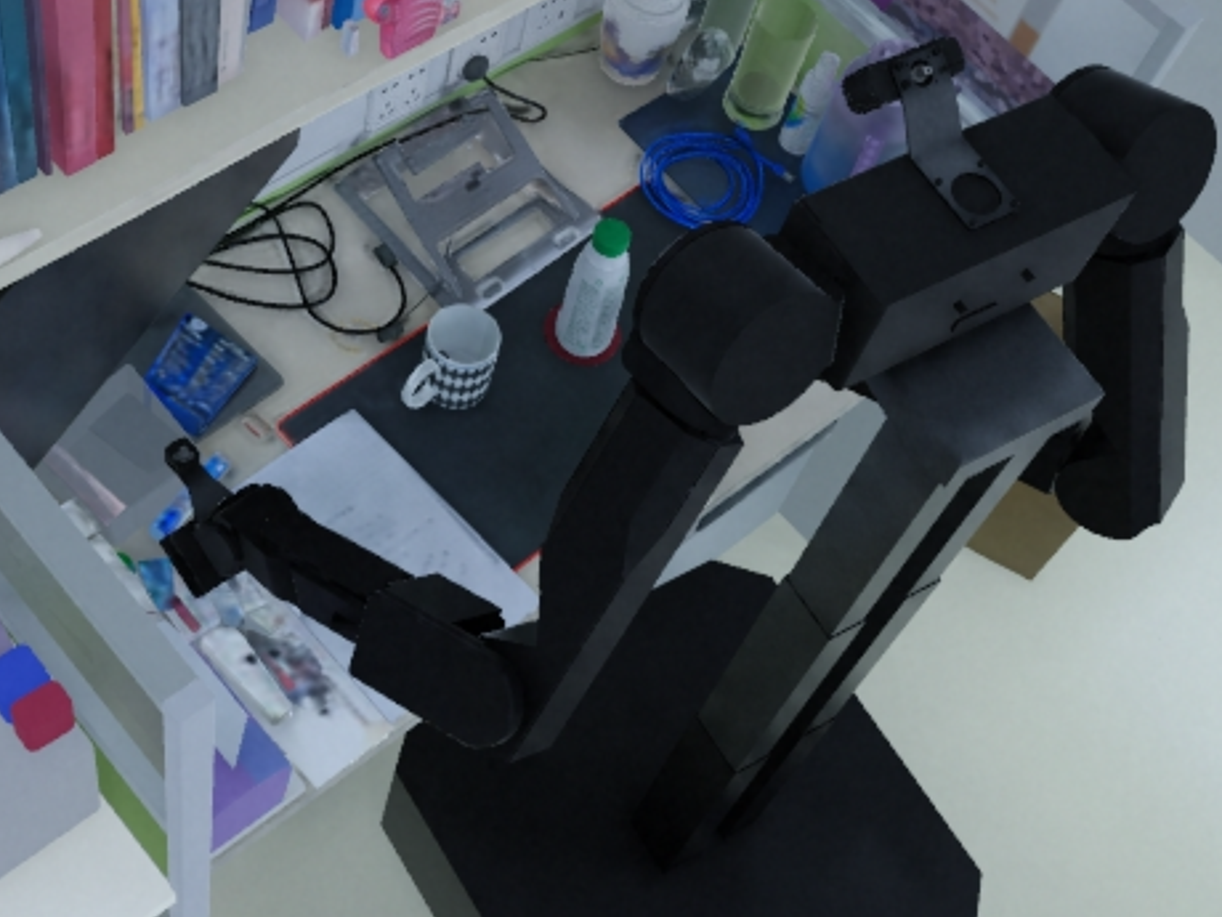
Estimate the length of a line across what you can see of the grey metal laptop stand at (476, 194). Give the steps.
Actual span ≈ 20.9 cm
Endpoints: (401, 262), (530, 147)
Span in pixels = sqrt((530 - 401)^2 + (262 - 147)^2) = 173 px
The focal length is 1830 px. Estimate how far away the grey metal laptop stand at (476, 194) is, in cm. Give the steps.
Distance = focal length * actual span / span in pixels = 1830 * 20.9 / 173 = 221.1 cm
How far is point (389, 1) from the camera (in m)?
1.51
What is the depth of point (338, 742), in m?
1.79
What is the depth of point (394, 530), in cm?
191.2
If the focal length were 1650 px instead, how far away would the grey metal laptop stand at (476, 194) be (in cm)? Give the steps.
Distance = focal length * actual span / span in pixels = 1650 * 20.9 / 173 = 199.3 cm
